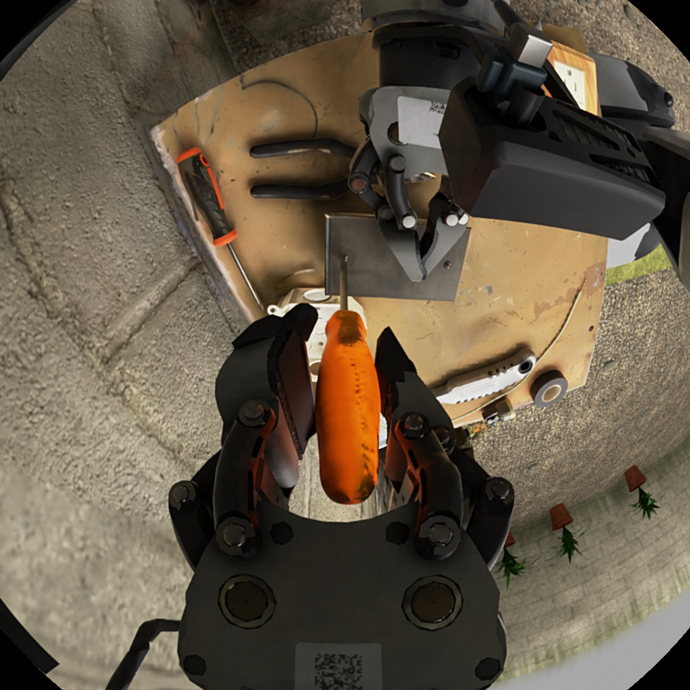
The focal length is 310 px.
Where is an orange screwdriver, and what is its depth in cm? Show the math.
Pixel: (350, 385)
Edge pixels: (316, 381), (378, 381)
Apparent span = 378 - 316 = 62 px
Real span ≈ 2.1 cm
Depth = focal length × real span / apparent span = 310 × 2.1 / 62 = 10.5 cm
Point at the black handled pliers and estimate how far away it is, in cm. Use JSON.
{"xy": [286, 147], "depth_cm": 20.0}
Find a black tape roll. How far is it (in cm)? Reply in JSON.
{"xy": [552, 382], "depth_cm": 35.0}
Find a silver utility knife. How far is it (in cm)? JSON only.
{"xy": [518, 368], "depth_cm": 33.7}
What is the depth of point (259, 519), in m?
0.062
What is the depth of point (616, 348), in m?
1.319
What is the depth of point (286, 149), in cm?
20.1
